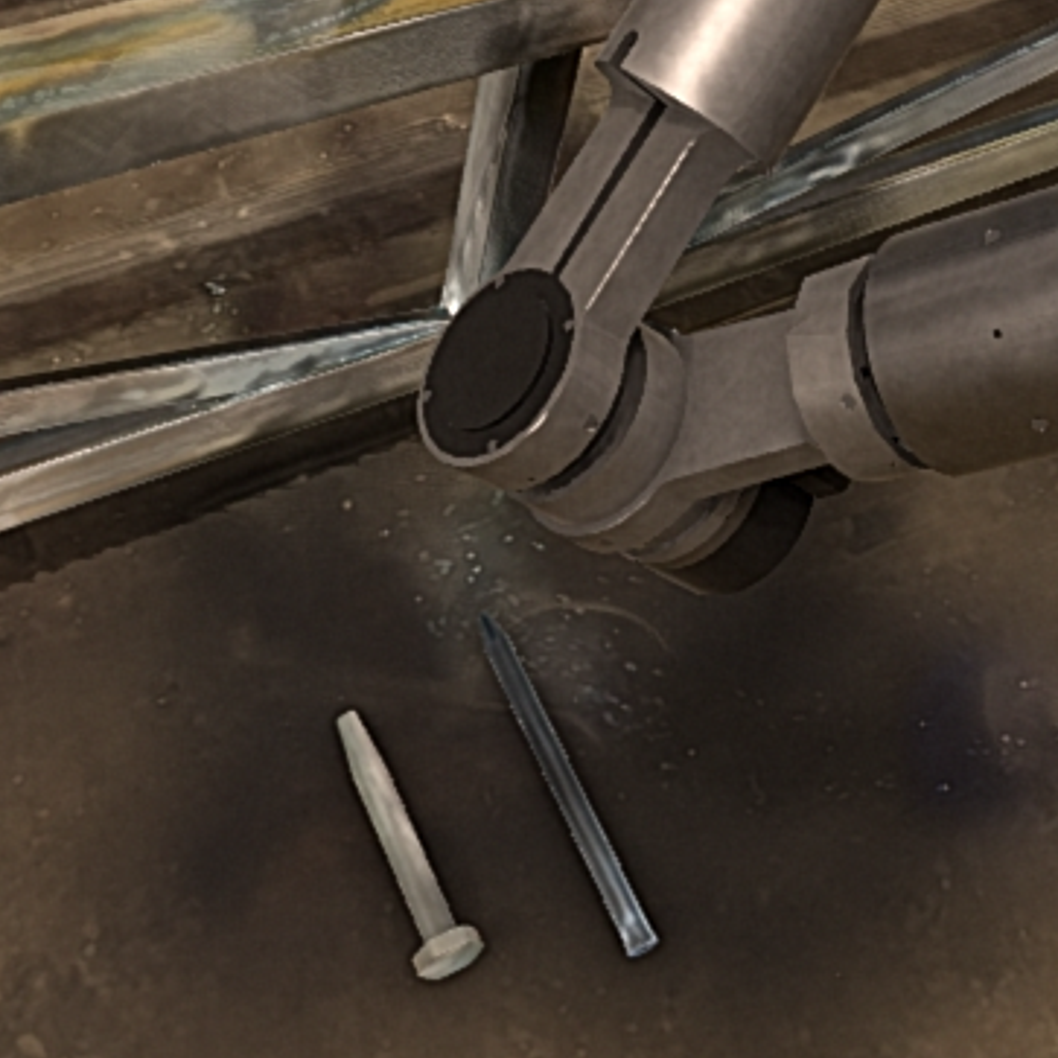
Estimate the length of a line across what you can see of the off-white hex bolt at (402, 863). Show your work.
Actual size ≈ 14.0 cm
Opposite edges: (344, 746), (455, 970)
Size in pixels = √((455 - 344)² + (970 - 746)²) = 250 px
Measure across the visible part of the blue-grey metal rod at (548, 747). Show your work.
Actual size ≈ 21.6 cm
Opposite edges: (484, 612), (645, 952)
Size in pixels = √((645 - 484)² + (952 - 612)²) = 376 px
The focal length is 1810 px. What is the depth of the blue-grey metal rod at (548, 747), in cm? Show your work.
Distance = focal length · actual size / size in pixels = 1810 · 21.6 / 376 = 104.0 cm
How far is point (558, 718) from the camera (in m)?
1.041
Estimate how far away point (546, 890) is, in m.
0.981
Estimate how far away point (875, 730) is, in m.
1.069
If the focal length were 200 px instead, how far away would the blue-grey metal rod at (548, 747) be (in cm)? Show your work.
Distance = focal length · actual size / size in pixels = 200 · 21.6 / 376 = 11.5 cm
